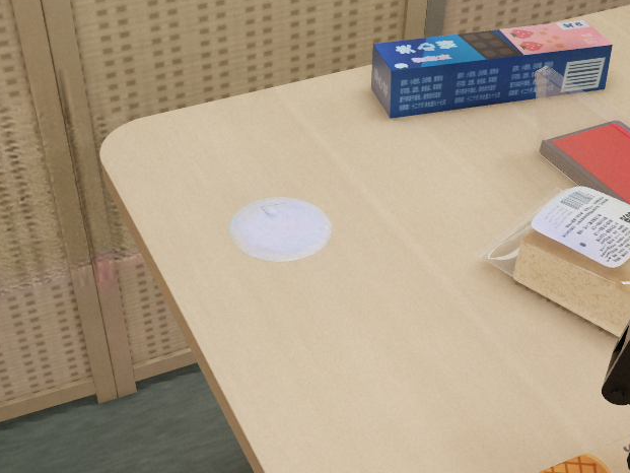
How much distance separates the camera from the round disc at (278,237)?
Answer:
The camera is 68.2 cm from the round disc at (278,237).
From the camera, how far is the point at (270,233)?
Answer:
It's 68.4 cm away.
Estimate the true distance between the blue cookie box at (574,52) and the point at (117,143).
Answer:
Roughly 41.1 cm.
Quick check: how far is the round disc at (278,237) from the point at (270,233)?
Answer:
About 0.7 cm, straight-line.
distance from camera to the point at (117,143)?
Answer:
Depth: 77.9 cm.
In terms of distance to the camera, which is greater: the point at (535,411) or the blue cookie box at (574,52)?
Answer:
the blue cookie box at (574,52)
